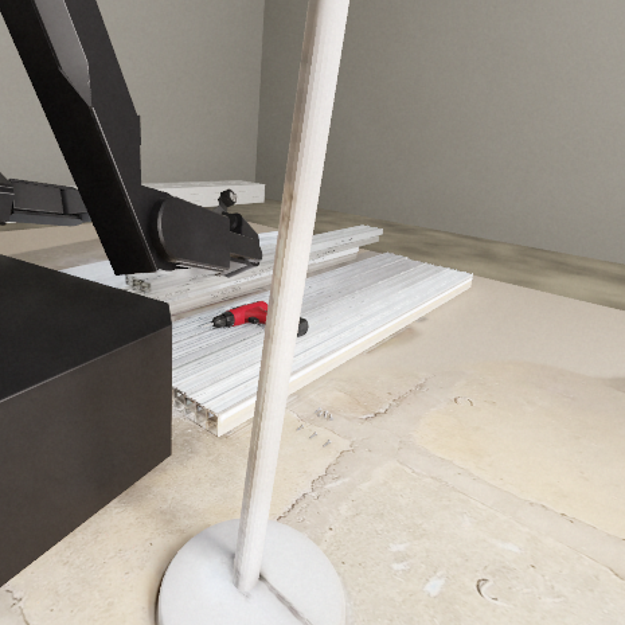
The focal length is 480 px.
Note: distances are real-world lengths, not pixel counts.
What's the spatial distance between pixel 74,367 and pixel 113,200? Roughly is fine. approx. 19 cm
Camera-to-pixel 210,348 range? Roughly is fine. approx. 105 cm
Which sits further from the lens, pixel 360,338 or pixel 153,371? pixel 360,338
Tell me the distance from the viewpoint to pixel 265,436. Roughly is fine. approx. 47 cm
Let me know the depth of pixel 74,367. Roughly is fine. approx. 51 cm
